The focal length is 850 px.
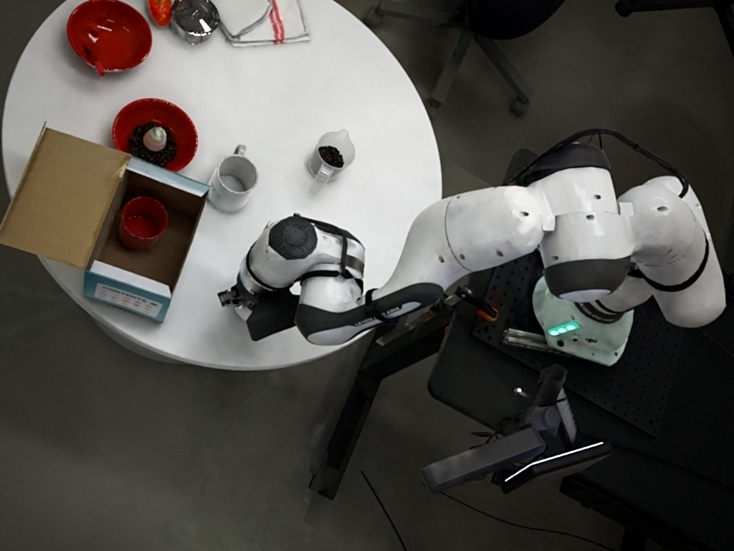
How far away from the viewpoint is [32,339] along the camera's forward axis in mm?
2181

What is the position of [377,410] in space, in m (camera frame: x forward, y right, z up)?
(2.473, 0.030, -0.395)

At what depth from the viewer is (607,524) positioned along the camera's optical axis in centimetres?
264.2

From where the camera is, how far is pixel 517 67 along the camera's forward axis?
307.4 cm

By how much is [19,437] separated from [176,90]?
3.232ft

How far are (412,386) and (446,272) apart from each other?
1404mm

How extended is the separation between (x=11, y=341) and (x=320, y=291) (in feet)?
4.00

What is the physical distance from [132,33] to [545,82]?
1.80 metres

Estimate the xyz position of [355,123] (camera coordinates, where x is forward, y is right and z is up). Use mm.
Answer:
(1865, -24, 336)

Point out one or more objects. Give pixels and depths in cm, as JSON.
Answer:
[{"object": "cardboard box", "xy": [74, 195], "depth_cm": 143.0}, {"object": "white mug", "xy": [233, 191], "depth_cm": 160.3}, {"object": "clear measuring cup", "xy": [315, 162], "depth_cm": 173.7}, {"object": "red bowl", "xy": [186, 146], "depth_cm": 167.4}]

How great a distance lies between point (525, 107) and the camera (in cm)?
296.3

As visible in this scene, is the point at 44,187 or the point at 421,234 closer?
the point at 421,234

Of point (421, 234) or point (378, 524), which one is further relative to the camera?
point (378, 524)

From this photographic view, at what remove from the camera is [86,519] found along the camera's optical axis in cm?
210.1

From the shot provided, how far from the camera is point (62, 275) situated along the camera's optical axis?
1537 millimetres

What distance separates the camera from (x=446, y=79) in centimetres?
279.3

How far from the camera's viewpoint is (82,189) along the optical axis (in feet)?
4.71

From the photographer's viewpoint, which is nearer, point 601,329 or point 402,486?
point 601,329
